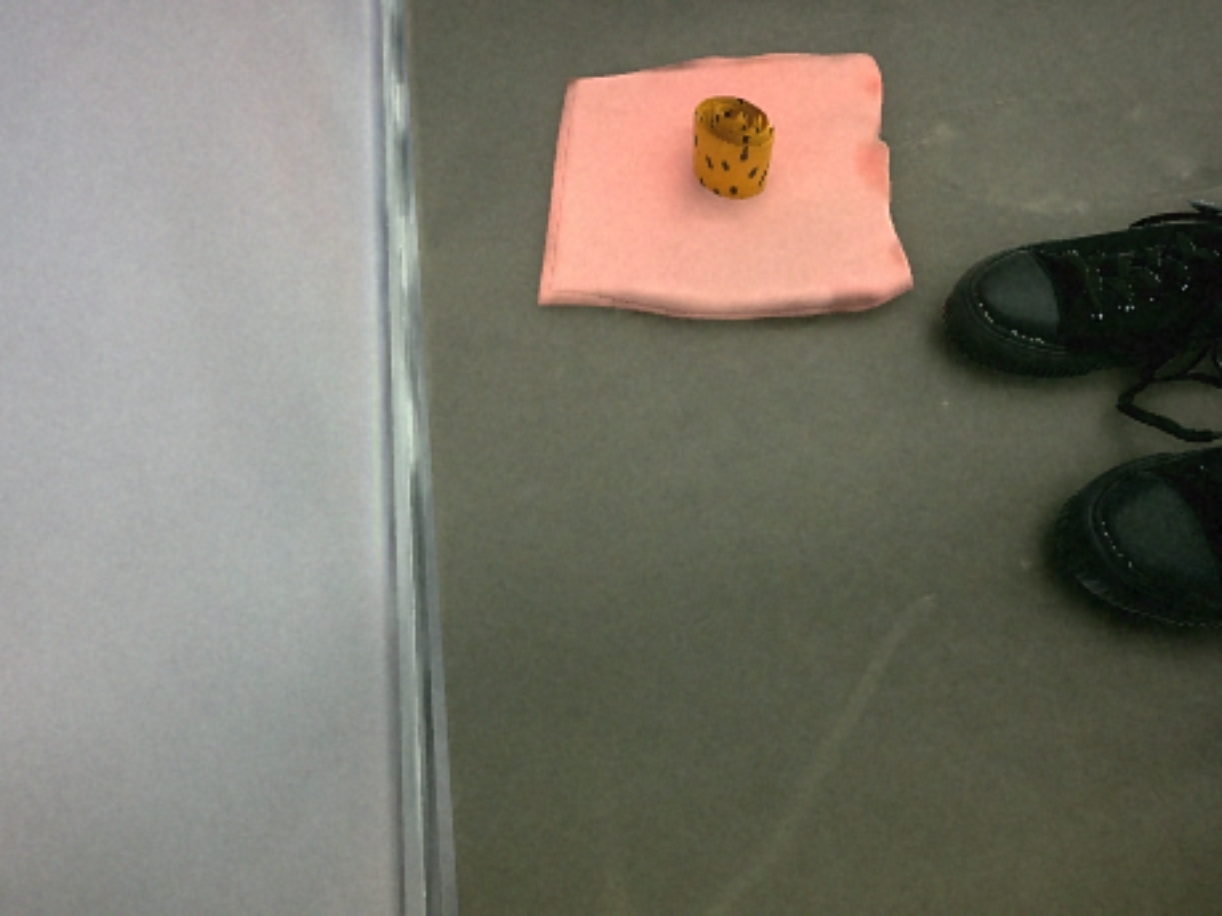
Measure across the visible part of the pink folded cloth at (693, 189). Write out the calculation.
True span ≈ 24.7 cm
Edges: (551, 196), (889, 180)
Span in the image = sqrt((889 - 551)^2 + (196 - 180)^2) = 338 px
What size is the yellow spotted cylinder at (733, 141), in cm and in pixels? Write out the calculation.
True span ≈ 6.9 cm
Edges: (733, 95), (733, 199)
Span in the image = 199 - 95 = 104 px
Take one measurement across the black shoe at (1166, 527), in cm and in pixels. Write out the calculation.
True span ≈ 9.1 cm
Edges: (1166, 452), (1166, 622)
Span in the image = 622 - 452 = 170 px
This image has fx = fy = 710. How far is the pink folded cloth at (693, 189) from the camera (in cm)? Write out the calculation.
Depth = focal length * true span / span in the image = 710 * 24.7 / 338 = 51.9 cm
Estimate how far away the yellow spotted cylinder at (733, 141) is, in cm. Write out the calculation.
Depth = focal length * true span / span in the image = 710 * 6.9 / 104 = 47.1 cm
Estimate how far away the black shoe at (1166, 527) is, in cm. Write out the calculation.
Depth = focal length * true span / span in the image = 710 * 9.1 / 170 = 38.0 cm
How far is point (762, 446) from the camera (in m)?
0.451
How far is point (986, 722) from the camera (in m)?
0.370
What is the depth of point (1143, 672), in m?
0.373
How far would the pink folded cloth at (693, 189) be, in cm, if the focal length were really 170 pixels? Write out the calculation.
Depth = focal length * true span / span in the image = 170 * 24.7 / 338 = 12.4 cm
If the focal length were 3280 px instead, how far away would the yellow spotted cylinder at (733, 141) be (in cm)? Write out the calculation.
Depth = focal length * true span / span in the image = 3280 * 6.9 / 104 = 217.6 cm
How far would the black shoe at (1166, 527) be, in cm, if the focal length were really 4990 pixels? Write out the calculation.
Depth = focal length * true span / span in the image = 4990 * 9.1 / 170 = 267.1 cm
